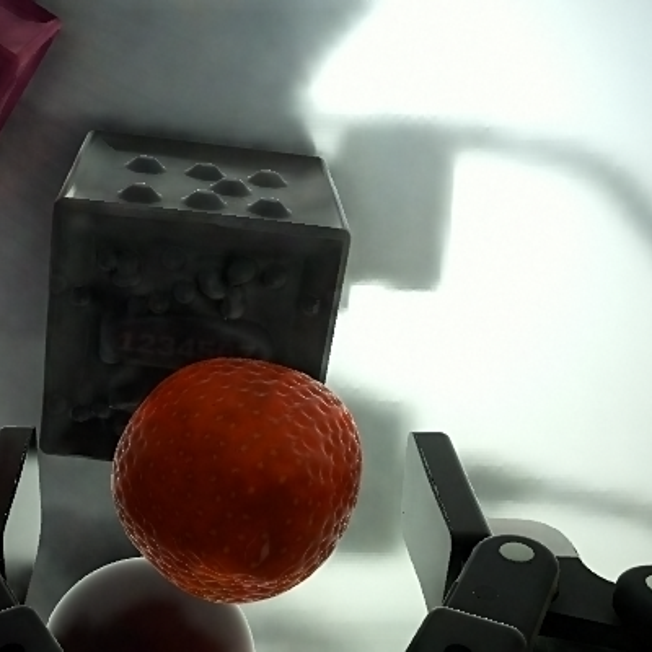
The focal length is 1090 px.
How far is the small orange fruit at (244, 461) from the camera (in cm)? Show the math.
Physical size ≈ 4.2 cm
Edge pixels: (181, 588), (291, 368)
Apparent size = √((291 − 181)² + (588 − 368)²) = 246 px
Depth = focal length × physical size ÷ apparent size = 1090 × 4.2 ÷ 246 = 18.6 cm
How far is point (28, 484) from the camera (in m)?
0.185
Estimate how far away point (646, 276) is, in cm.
26.0
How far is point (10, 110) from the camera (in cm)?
24.4
